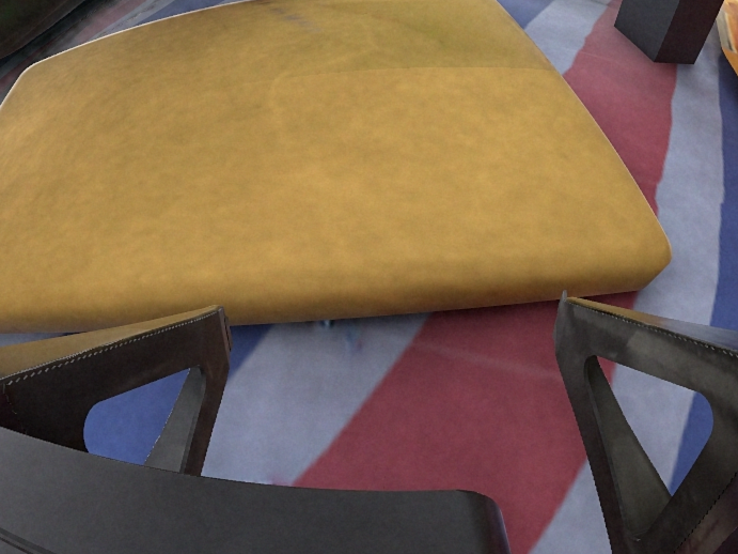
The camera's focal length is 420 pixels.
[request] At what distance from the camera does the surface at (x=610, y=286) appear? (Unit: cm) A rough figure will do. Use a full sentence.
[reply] In camera coordinates, the surface at (x=610, y=286) has a depth of 13 cm.
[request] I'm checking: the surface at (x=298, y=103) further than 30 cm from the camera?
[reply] No
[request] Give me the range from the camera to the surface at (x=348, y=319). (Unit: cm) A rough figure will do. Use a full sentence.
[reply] The surface at (x=348, y=319) sits 15 cm from the camera.
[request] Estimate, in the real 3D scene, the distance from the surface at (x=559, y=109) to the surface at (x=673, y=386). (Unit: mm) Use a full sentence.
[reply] The segment joining the surface at (x=559, y=109) and the surface at (x=673, y=386) has a length of 122 mm.
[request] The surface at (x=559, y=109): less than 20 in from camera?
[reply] Yes
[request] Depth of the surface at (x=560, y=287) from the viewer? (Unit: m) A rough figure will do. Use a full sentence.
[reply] From where the picture was taken, the surface at (x=560, y=287) is about 0.13 m away.
